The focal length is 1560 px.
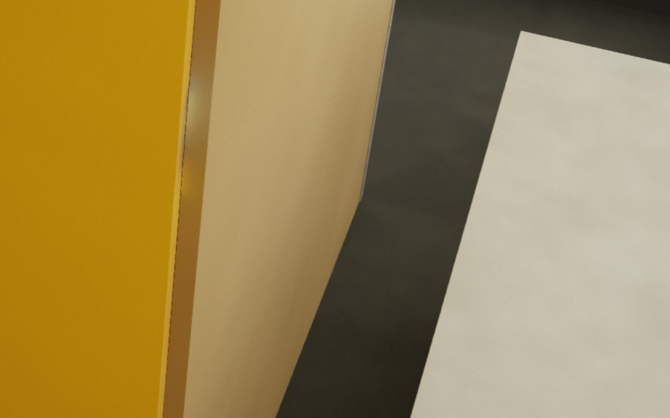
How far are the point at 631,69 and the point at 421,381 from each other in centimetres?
110.0

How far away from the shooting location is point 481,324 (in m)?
2.51

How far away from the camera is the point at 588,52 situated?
3.24 m

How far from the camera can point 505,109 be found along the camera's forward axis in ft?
9.95

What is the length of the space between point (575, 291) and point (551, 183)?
30.4cm

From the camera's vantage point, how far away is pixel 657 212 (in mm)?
2818

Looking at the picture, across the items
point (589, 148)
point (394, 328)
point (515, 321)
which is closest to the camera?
point (515, 321)

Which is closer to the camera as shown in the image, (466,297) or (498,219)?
(466,297)

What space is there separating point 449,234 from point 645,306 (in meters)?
1.32

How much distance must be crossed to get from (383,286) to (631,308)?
46.20 inches

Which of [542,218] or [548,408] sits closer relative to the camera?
[548,408]

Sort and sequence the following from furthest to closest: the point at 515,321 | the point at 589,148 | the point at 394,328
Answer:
the point at 394,328 → the point at 589,148 → the point at 515,321

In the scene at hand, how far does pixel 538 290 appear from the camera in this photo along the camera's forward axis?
259.9cm

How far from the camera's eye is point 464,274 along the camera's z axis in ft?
8.56

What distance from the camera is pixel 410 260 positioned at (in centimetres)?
379.5

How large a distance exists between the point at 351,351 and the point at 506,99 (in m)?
0.76

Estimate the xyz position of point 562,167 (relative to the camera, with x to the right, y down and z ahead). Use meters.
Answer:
(0.422, -0.078, 2.897)

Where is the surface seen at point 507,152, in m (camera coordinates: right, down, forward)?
(0.323, -0.105, 2.913)

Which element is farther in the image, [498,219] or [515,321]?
[498,219]

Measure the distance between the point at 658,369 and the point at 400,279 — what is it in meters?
1.31

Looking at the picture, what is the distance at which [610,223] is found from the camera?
2.77 m

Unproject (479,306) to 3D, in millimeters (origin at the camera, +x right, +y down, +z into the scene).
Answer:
(236, 160, 2548)

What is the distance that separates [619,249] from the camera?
2.72 metres
